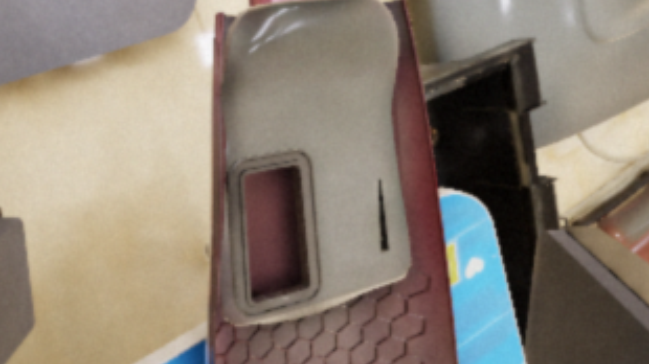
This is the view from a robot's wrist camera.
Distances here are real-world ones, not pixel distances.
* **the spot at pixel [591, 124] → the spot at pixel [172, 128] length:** 423 millimetres.
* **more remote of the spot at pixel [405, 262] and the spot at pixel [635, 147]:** The spot at pixel [635, 147].
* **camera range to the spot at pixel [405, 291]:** 255 millimetres.
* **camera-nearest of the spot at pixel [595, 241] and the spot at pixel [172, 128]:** The spot at pixel [595, 241].
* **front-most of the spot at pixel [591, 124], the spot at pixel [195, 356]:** The spot at pixel [195, 356].
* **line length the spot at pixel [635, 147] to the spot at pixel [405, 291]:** 610 millimetres.
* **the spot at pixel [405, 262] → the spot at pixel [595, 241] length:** 175 millimetres.
